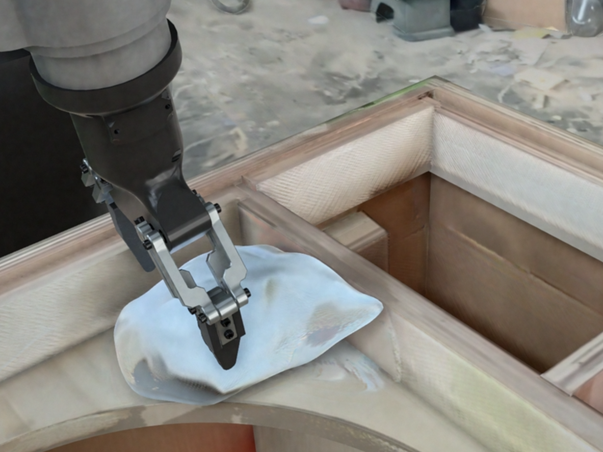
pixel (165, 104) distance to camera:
408 millimetres
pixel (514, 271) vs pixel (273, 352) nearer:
Pixel (273, 352)
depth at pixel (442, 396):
500 millimetres
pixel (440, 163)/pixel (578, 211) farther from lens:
Pixel (440, 163)
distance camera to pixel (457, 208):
754 millimetres
